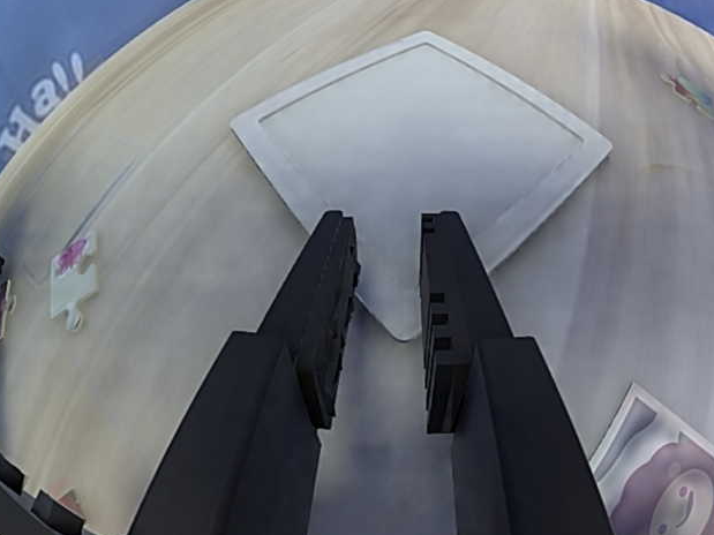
- The surface at <346, 22>: still ahead of the fingertips after they advance 20 centimetres in the direction they face? Reply YES or NO.
= NO
- Q: in the tool frame, how should the end effector translate to align with the surface at <114, 243> (centimeters)? Count right and down as positive.
= [-10.6, 1.7]
- How close are the fingertips to the surface at <8, 205>, distance-wise (centimeters)?
= 24.7
